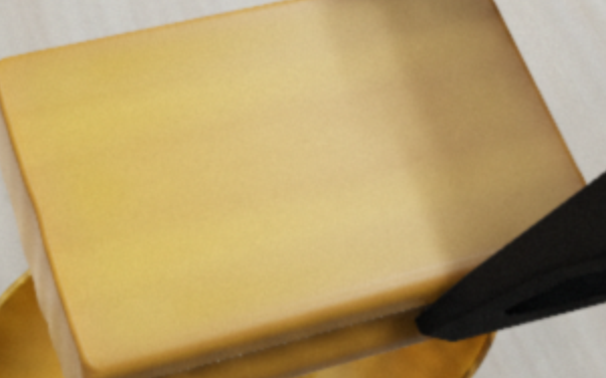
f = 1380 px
Q1. Distance of the orange rectangular block located at [405, 171] from the lens, in centimeters? Number only.
A1. 26.5

Q2. Depth estimate for the surface at [43, 139], please. Give it in centimeters. Number only.
A2. 25.6

Q3. Need depth of the surface at [51, 216] from the camera. Give it in centimeters. Number only.
A3. 24.8

Q4. What's the distance from my viewpoint to the surface at [79, 167], in centimeters? Number only.
A4. 25.4

